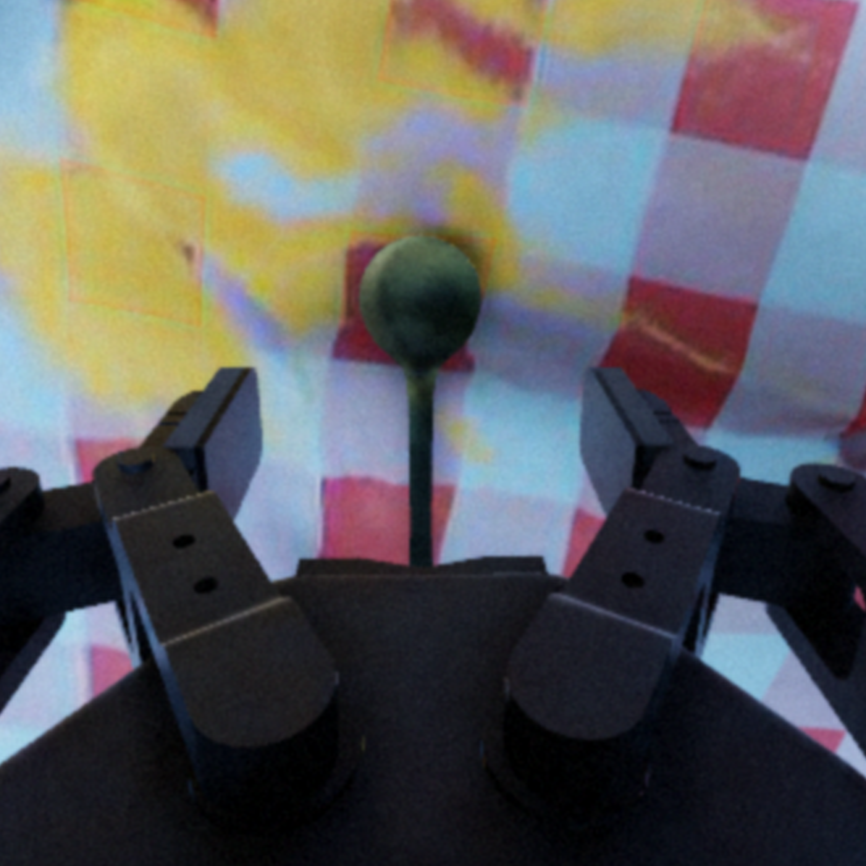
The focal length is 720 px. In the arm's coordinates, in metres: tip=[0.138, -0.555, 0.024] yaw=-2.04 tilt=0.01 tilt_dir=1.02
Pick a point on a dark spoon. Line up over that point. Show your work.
Dark spoon: at (421, 318)
Going straight down, the gripper lands at: (423, 322)
Error right in the image ≈ -0.002 m
Error up in the image ≈ 0.001 m
Image right, in the arm's axes = (cos(yaw), sin(yaw)) = (cos(-2.04), sin(-2.04)) = (-0.452, -0.892)
Image up, in the arm's axes = (-sin(yaw), cos(yaw)) = (0.892, -0.452)
Move = error right × image right + error up × image up = -0.002 × (-0.452, -0.892) + 0.001 × (0.892, -0.452) = (0.002, 0.001) m
Target = tip + move = (0.138, -0.555) + (0.002, 0.001) = (0.140, -0.554) m
Distance to move = √(0.002² + 0.001²) = 0.002 m
Lined up already (within 0.02 m)? 0.002 < 0.02, so yes
